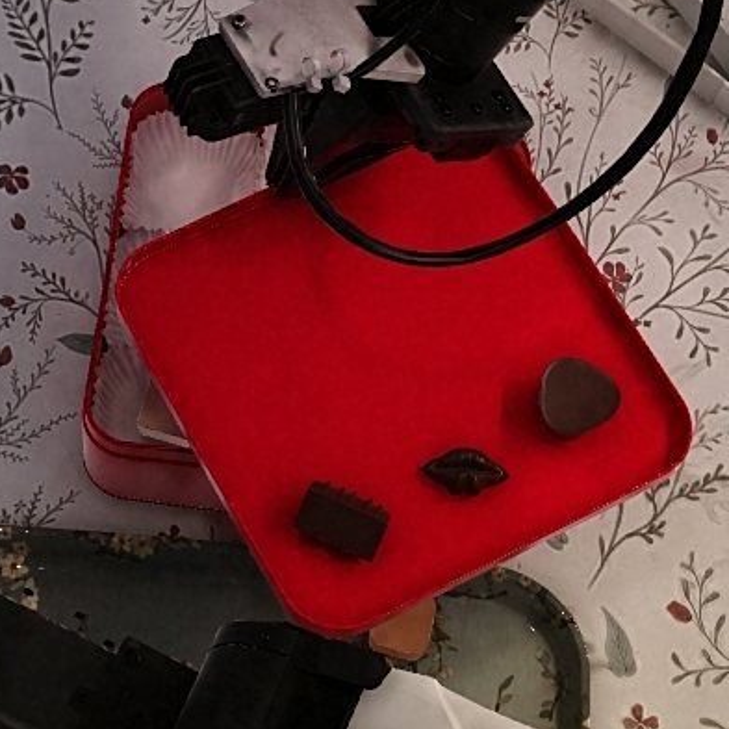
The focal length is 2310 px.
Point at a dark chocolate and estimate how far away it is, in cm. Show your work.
Position in the image: (479, 470)
Edge pixels: (449, 493), (481, 450)
Span in the image = √((481 - 449)² + (493 - 450)²) = 54 px
Physical span ≈ 2.1 cm
Depth = focal length × physical span / span in the image = 2310 × 2.1 / 54 = 89.8 cm
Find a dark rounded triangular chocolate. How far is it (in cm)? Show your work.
Position in the image: (564, 409)
Edge pixels: (539, 399), (620, 399)
Span in the image = 620 - 539 = 81 px
Physical span ≈ 3.3 cm
Depth = focal length × physical span / span in the image = 2310 × 3.3 / 81 = 94.1 cm
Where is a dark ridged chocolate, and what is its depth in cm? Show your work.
Position in the image: (319, 512)
Edge pixels: (302, 500), (382, 535)
Span in the image = √((382 - 302)² + (535 - 500)²) = 87 px
Physical span ≈ 3.4 cm
Depth = focal length × physical span / span in the image = 2310 × 3.4 / 87 = 90.3 cm
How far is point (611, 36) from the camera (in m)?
1.135
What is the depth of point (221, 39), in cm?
87.0
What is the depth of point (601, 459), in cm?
93.8
